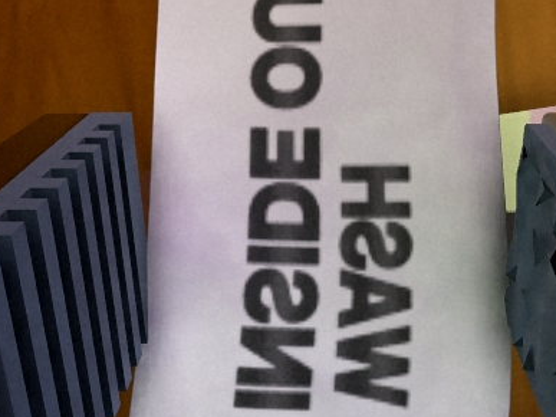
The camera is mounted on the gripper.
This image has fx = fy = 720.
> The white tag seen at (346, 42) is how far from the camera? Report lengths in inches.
3.0 in, roughly.
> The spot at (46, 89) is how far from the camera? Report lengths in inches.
5.5 in, roughly.
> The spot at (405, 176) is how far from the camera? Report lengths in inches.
3.0 in, roughly.
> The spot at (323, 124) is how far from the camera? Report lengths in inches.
3.0 in, roughly.
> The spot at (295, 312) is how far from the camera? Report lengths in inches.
3.0 in, roughly.
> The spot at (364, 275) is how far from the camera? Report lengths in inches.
3.0 in, roughly.
